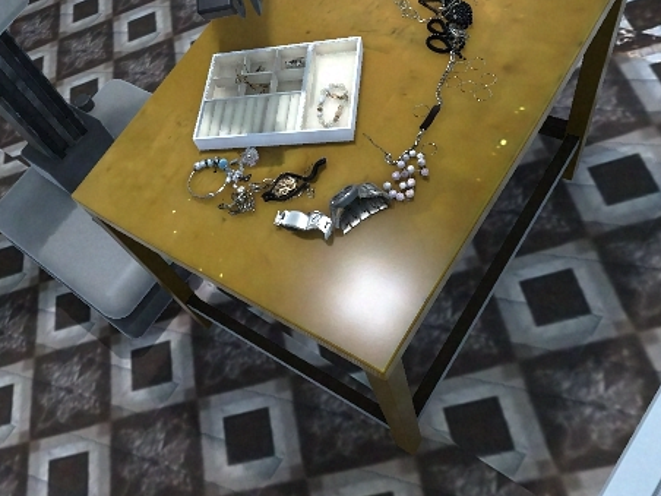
viewer distance to the silver wristwatch at 341,208: 69.4 centimeters
the white jewelry tray at 261,123 depth estimate: 78.9 centimeters
point 448,60/point 228,401 closer to camera: point 448,60
camera depth of point 184,227: 75.9 centimeters
camera range to point 323,404: 112.9 centimeters
more remote of point 508,427 and point 592,21: point 508,427
